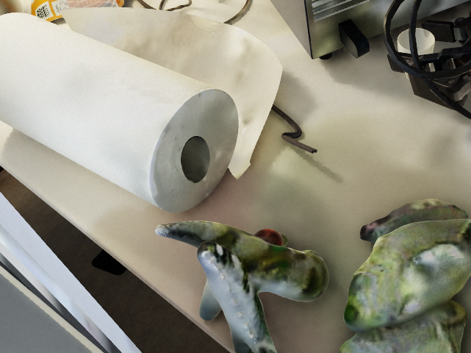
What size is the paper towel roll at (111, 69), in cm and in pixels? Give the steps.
Physical size ≈ 29.9 cm
Opposite edges: (7, 13), (254, 147)
Size in pixels = √((254 − 7)² + (147 − 13)²) = 281 px
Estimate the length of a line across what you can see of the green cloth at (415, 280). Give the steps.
Physical size ≈ 7.9 cm
Opposite edges: (357, 269), (461, 290)
Size in pixels = √((461 − 357)² + (290 − 269)²) = 106 px
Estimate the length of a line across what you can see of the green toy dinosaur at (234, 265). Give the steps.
Physical size ≈ 8.4 cm
Opposite edges: (199, 311), (264, 228)
Size in pixels = √((264 − 199)² + (311 − 228)²) = 105 px
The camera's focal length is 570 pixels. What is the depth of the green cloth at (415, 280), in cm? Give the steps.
Depth = focal length × physical size / size in pixels = 570 × 7.9 / 106 = 42.5 cm
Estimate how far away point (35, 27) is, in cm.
58.0
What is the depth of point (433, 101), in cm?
53.0
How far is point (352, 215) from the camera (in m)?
0.515
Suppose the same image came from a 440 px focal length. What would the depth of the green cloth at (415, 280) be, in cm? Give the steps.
Depth = focal length × physical size / size in pixels = 440 × 7.9 / 106 = 32.8 cm
